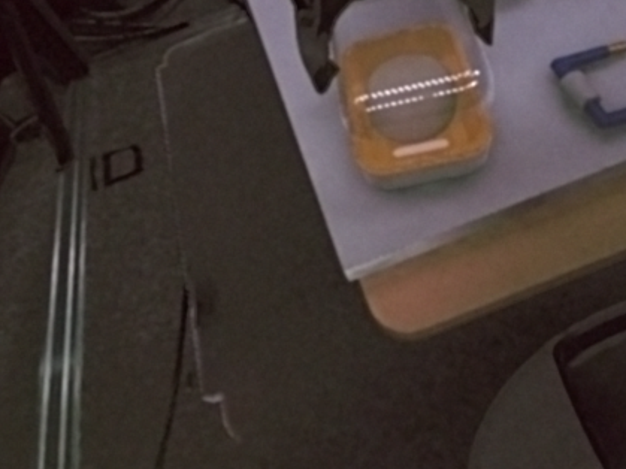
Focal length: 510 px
> is the blue u-shaped tube located at (x=575, y=81) closer than 620 mm to the camera
1) No
2) Yes
2)
> Quick one: depth of pixel (x=368, y=190)?
1) 186 mm
2) 368 mm
2)
> Tell me if pixel (x=510, y=435) is farther away than pixel (x=356, y=165).
1) Yes
2) No
1)
